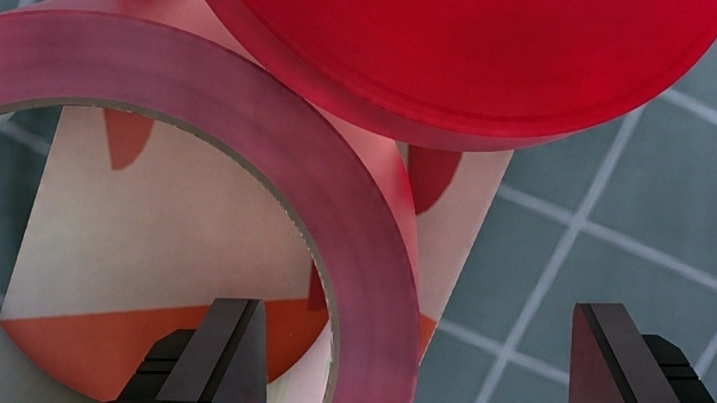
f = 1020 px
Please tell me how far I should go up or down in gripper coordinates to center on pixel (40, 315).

Down: 1.1 centimeters.

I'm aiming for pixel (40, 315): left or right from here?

Left.

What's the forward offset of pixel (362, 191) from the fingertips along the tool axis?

0.5 centimeters.

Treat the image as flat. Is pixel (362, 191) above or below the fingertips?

Above.

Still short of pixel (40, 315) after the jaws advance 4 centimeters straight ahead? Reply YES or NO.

YES.

